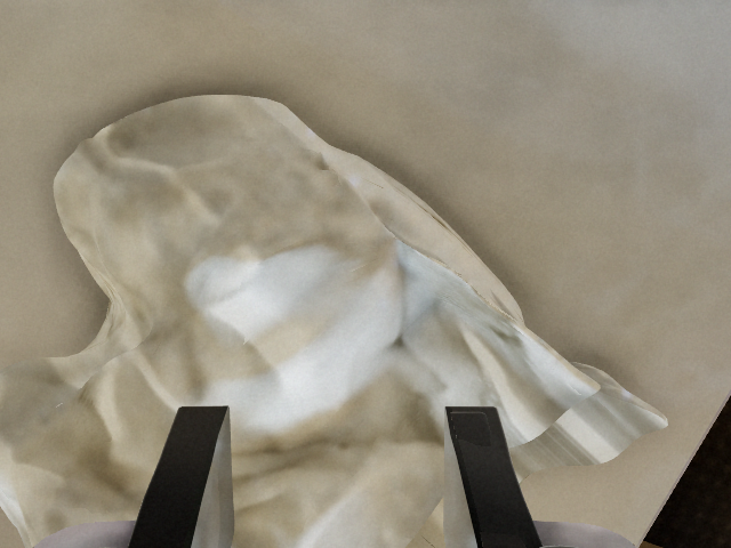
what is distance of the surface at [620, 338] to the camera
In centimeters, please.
Looks like 32.4cm.
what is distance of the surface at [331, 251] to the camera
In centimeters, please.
Looks like 20.8cm.
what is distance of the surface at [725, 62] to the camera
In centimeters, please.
Looks like 29.3cm.
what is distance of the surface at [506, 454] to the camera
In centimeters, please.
Looks like 11.1cm.
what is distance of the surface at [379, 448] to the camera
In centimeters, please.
Looks like 24.7cm.
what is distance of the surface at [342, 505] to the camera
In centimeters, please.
Looks like 23.7cm.
